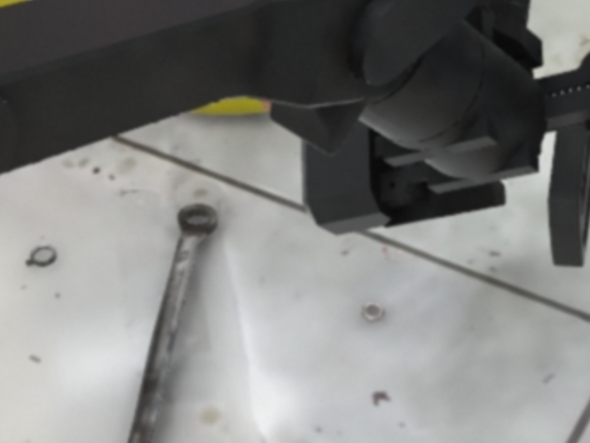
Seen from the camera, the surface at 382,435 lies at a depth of 88 cm.
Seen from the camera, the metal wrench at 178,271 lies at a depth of 94 cm.
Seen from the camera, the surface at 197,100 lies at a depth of 56 cm.
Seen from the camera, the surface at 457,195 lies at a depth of 81 cm.
